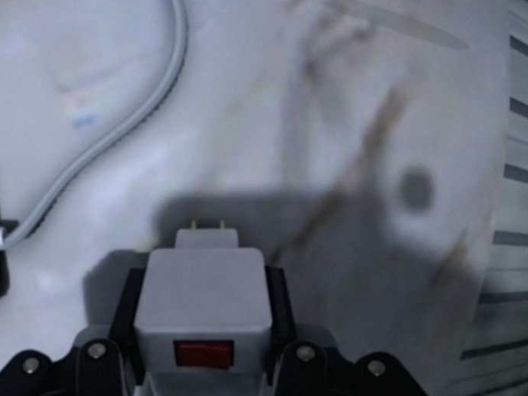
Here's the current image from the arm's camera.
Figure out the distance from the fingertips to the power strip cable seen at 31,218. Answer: 84 mm
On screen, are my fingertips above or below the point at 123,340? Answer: above
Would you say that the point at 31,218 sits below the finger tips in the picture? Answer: no
